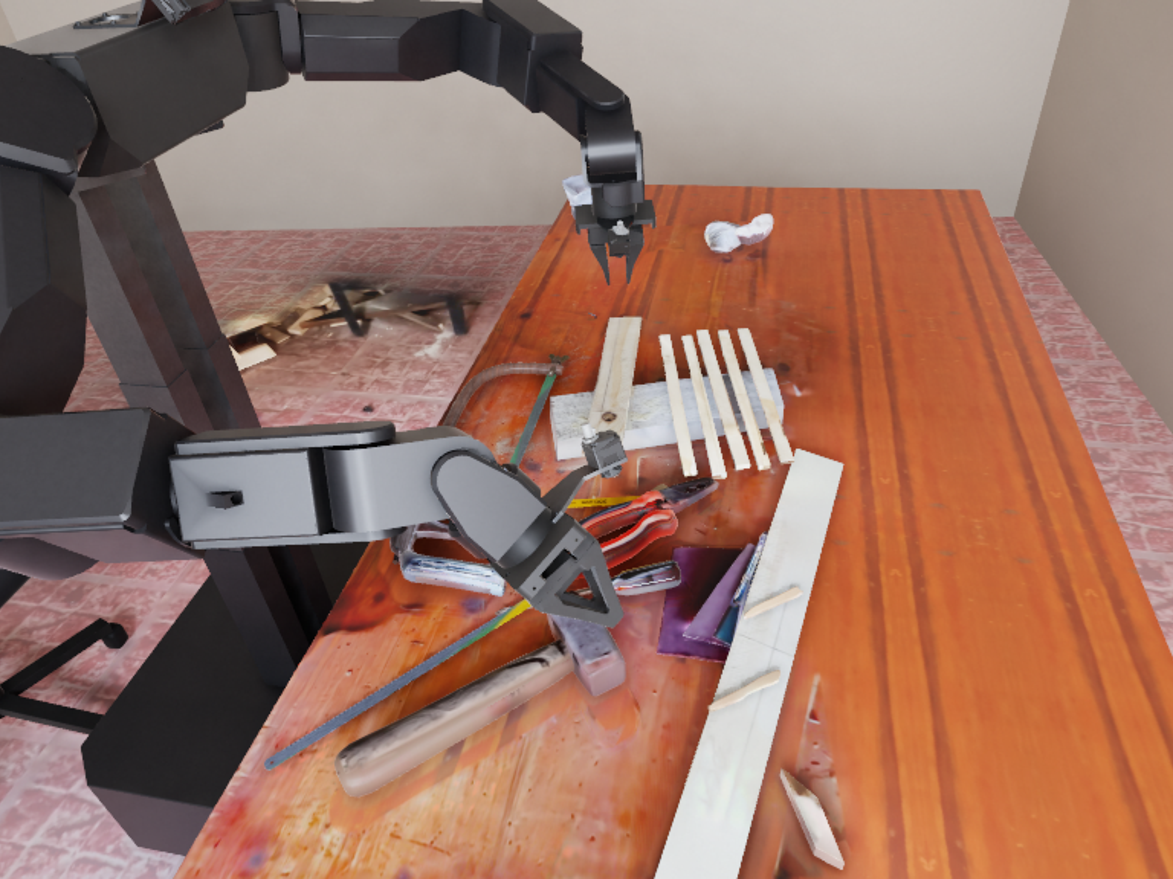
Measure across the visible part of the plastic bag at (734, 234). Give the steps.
Physical size ≈ 11.5 cm
Edge pixels: (705, 239), (771, 229)
Apparent size = √((771 - 705)² + (239 - 229)²) = 67 px
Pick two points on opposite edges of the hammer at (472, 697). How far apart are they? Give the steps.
Physical size ≈ 25.2 cm
Edge pixels: (336, 756), (612, 637)
Apparent size = √((612 - 336)² + (756 - 637)²) = 301 px
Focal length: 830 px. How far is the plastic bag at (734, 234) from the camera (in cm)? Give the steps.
Distance = focal length × physical size / apparent size = 830 × 11.5 / 67 = 142.5 cm
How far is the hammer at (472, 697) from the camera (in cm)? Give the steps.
Distance = focal length × physical size / apparent size = 830 × 25.2 / 301 = 69.5 cm
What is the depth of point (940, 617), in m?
0.795
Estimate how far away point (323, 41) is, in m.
1.053
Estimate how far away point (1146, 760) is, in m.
0.668
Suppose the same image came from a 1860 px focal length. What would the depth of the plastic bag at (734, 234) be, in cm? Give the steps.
Distance = focal length × physical size / apparent size = 1860 × 11.5 / 67 = 319.3 cm
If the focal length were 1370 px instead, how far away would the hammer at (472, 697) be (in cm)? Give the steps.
Distance = focal length × physical size / apparent size = 1370 × 25.2 / 301 = 114.7 cm
